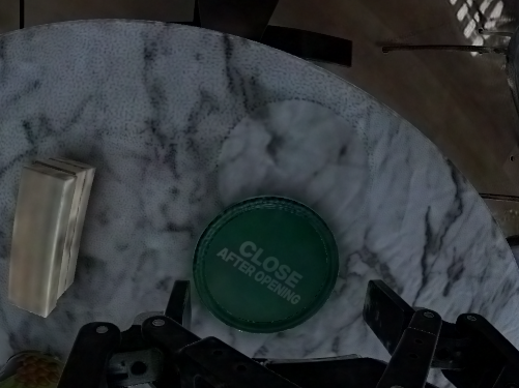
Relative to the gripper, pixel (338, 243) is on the right.
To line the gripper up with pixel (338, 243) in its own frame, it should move 1.7 inches to the right and 0.5 inches up.
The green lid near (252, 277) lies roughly 1.3 inches from the fingertips.
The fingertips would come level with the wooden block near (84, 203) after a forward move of 1.0 inches.
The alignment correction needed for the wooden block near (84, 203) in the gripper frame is 4.1 inches to the left and 1.6 inches up.
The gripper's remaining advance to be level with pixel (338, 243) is 1.4 inches.
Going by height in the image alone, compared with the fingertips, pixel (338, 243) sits higher.
